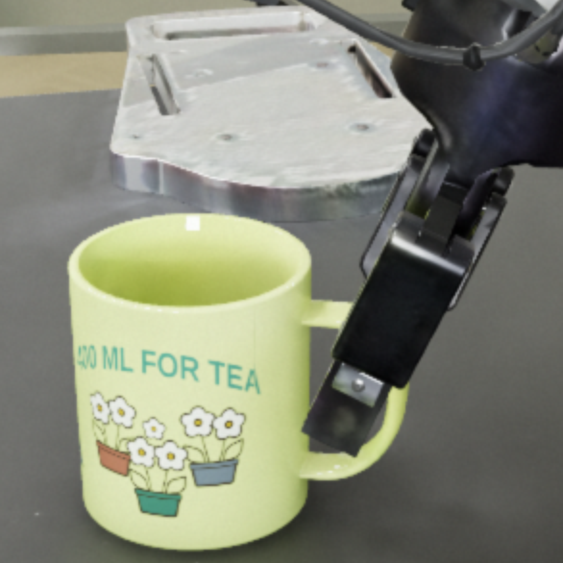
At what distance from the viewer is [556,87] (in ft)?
2.26

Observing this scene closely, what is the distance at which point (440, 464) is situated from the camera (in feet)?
2.75

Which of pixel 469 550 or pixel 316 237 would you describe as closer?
pixel 469 550

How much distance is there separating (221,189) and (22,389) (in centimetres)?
19.8

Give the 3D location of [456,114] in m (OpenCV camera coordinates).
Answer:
(0.056, -0.053, 0.698)

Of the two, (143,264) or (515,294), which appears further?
(515,294)

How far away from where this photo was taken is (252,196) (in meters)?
1.05

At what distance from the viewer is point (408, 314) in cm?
69.7

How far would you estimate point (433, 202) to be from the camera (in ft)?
2.31

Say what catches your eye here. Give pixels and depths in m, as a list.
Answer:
- yellow green mug (237, 391): 0.756 m

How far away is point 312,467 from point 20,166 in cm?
38.0

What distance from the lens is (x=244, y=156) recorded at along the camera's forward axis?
1082mm

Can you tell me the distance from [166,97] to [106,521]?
444mm

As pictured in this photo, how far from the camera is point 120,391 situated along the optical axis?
0.76 metres

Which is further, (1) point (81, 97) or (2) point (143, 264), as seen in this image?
(1) point (81, 97)

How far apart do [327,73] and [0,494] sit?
440 millimetres

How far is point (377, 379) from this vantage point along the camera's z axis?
732 millimetres

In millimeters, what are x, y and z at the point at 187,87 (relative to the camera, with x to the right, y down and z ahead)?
(-50, -104, 1175)
